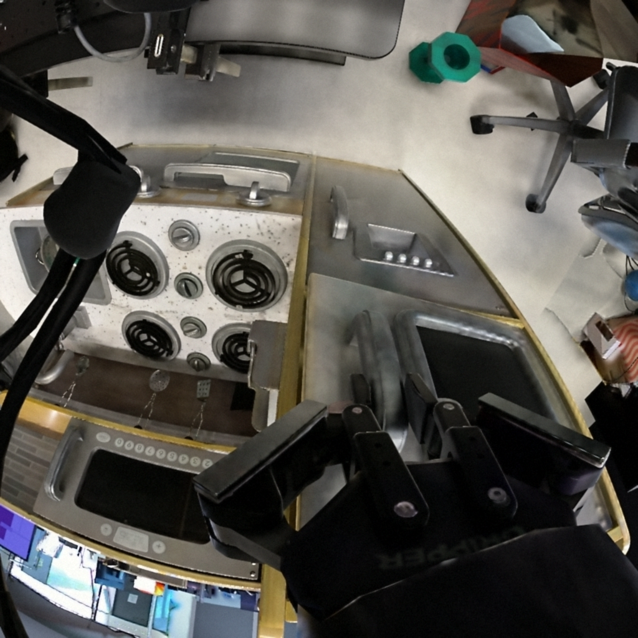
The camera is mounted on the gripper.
The gripper's remaining advance to be level with the grey cable at pixel column 145, row 43 is 0.045 m.
You point straight at the grey cable at pixel column 145, row 43 after moving 0.168 m to the left and 0.243 m up.
